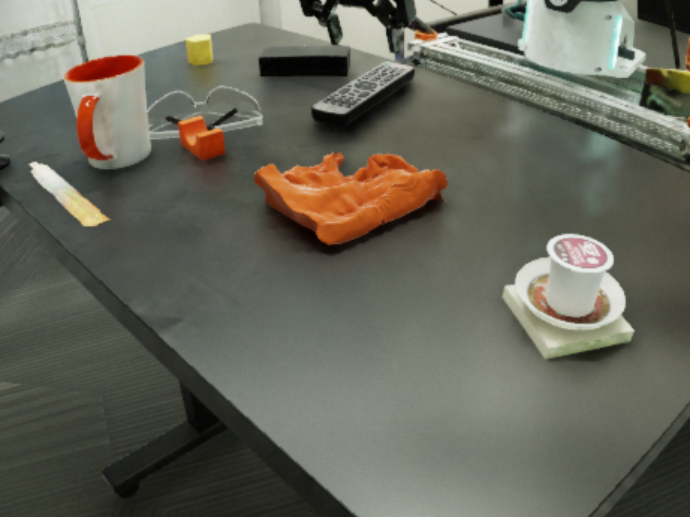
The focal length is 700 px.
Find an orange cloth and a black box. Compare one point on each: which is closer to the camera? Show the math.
Orange cloth: pixel (306, 188), depth ~ 62.9 cm
Black box: pixel (273, 60), depth ~ 93.5 cm
Comparison: 62.9 < 93.5
Closer to the camera: orange cloth
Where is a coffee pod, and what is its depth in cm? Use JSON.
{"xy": [578, 285], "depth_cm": 46.6}
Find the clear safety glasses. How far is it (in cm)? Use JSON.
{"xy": [226, 101], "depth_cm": 83.6}
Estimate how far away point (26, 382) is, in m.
1.75
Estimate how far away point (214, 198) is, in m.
0.68
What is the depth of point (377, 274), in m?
0.57
